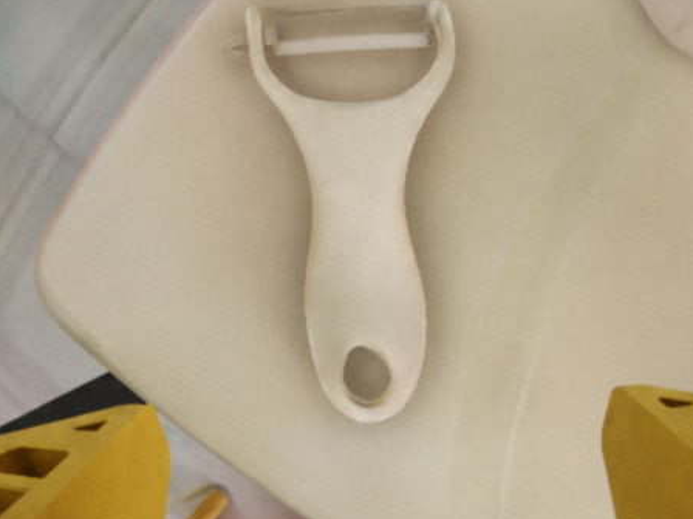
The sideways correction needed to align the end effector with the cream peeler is 4 mm to the left.
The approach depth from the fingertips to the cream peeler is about 67 mm.
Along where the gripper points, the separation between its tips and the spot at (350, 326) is 59 mm.
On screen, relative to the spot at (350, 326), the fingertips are lower.
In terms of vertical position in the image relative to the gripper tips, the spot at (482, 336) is further up.
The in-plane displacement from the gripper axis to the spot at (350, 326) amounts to 8 mm to the left and 21 mm down.
